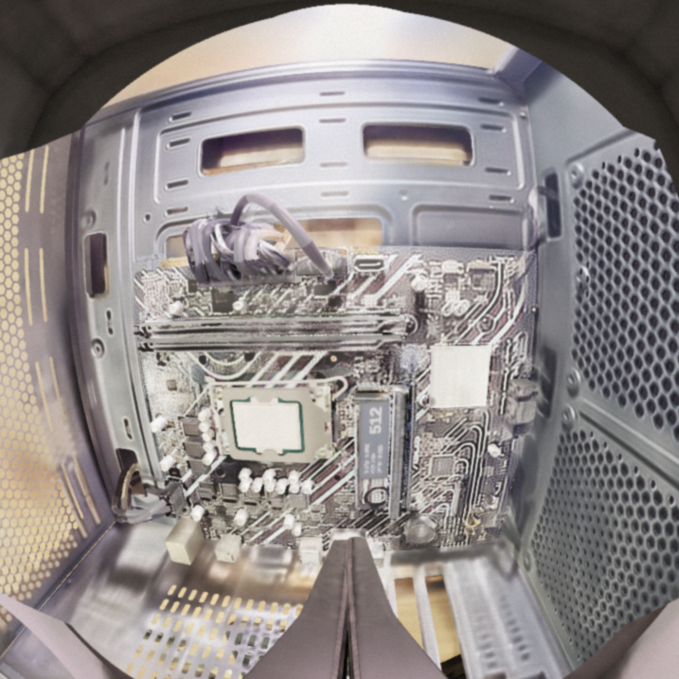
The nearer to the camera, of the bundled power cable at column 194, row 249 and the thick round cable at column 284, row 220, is the thick round cable.
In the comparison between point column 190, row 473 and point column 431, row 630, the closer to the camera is point column 431, row 630.
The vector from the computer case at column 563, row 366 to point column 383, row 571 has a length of 17 cm.
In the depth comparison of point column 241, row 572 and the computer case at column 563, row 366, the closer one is the computer case at column 563, row 366.
